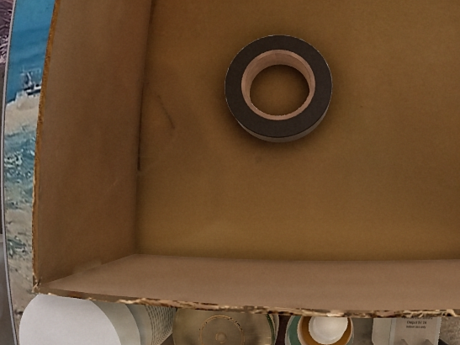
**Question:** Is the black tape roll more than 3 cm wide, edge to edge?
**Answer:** Yes.

